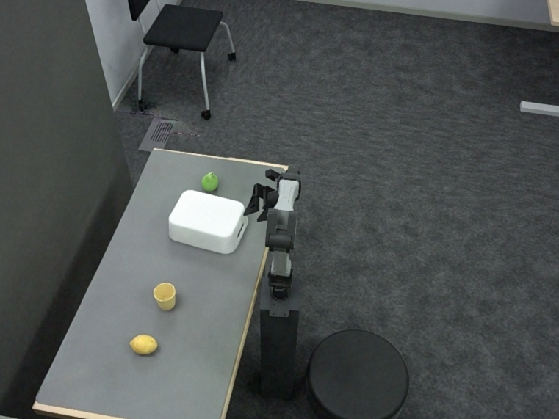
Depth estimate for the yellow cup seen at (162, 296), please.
2.09 m
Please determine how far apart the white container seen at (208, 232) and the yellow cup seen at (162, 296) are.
0.29 m
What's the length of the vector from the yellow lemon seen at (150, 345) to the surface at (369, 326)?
1.34 m
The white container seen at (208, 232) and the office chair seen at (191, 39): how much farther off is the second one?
1.52 m
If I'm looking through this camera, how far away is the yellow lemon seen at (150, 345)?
1.92 m
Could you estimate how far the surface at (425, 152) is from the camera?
3.76 m
